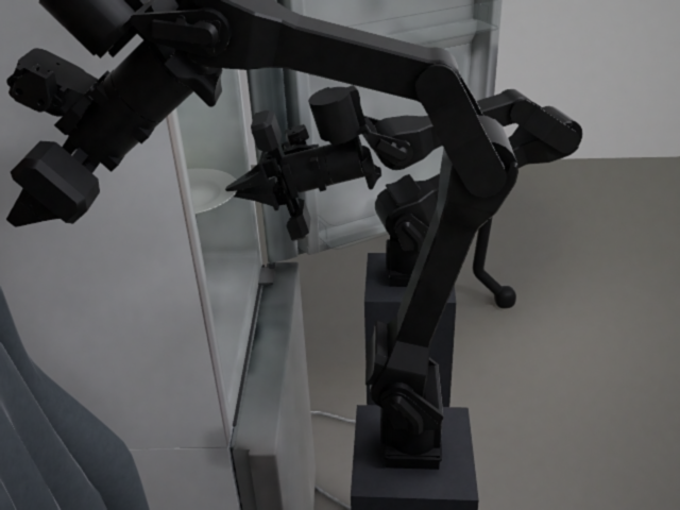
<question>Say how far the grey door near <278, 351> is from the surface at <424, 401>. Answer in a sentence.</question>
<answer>The direct distance between the grey door near <278, 351> and the surface at <424, 401> works out to 0.51 m.</answer>
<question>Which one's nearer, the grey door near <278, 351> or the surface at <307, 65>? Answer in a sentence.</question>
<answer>The grey door near <278, 351> and the surface at <307, 65> differ in depth, and the closer of them is the surface at <307, 65>.</answer>
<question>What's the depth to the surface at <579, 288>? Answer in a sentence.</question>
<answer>The surface at <579, 288> has a depth from the camera of 2.43 m.</answer>
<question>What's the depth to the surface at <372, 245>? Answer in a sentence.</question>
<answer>The depth of the surface at <372, 245> is 2.72 m.</answer>
